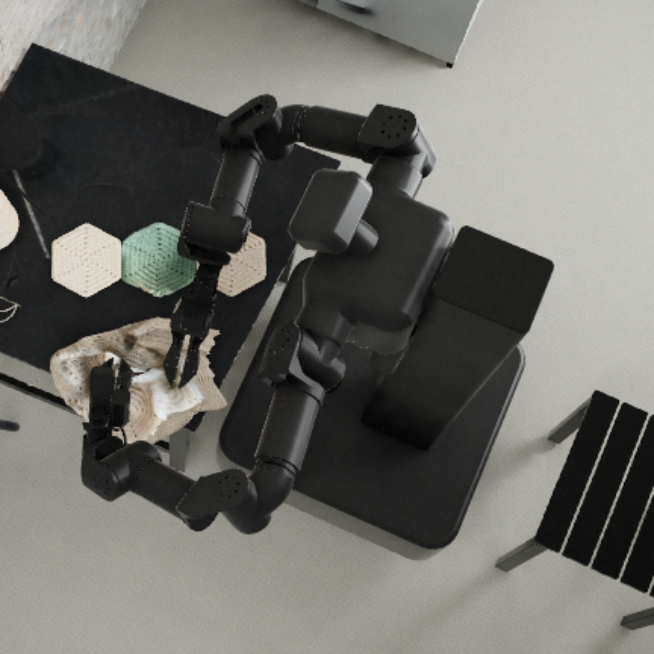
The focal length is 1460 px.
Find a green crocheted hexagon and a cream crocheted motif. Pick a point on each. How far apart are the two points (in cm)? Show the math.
Green crocheted hexagon: at (168, 273), depth ≈ 321.0 cm
Cream crocheted motif: at (88, 255), depth ≈ 322.6 cm
Difference across the image ≈ 18.1 cm
Depth difference = 322.6 - 321.0 = 1.6 cm
Total distance = √(difference across the image² + depth difference²) = √(18.1² + 1.6²) = 18.2 cm
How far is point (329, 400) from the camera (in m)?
3.571
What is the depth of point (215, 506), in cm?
253.9
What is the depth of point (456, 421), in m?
3.552
